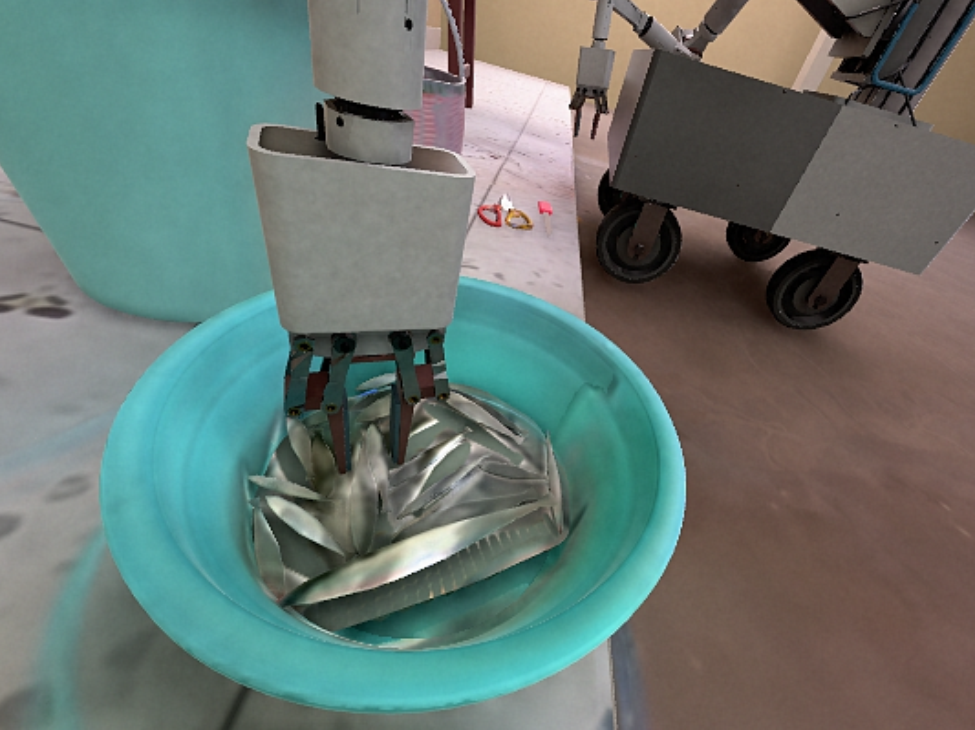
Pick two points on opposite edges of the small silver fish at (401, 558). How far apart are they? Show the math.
Real size ~ 17.0 cm
Endpoints: (280, 604), (555, 501)
Size in pixels = sqrt((555 - 280)**2 + (604 - 501)**2) = 294 px
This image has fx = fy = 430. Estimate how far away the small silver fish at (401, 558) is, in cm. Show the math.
Distance = focal length * real size / size in pixels = 430 * 17.0 / 294 = 24.9 cm
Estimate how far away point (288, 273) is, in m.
0.18
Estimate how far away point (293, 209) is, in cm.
16.8
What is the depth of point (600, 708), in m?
0.25
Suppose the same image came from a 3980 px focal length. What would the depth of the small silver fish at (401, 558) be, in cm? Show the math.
Distance = focal length * real size / size in pixels = 3980 * 17.0 / 294 = 230.1 cm
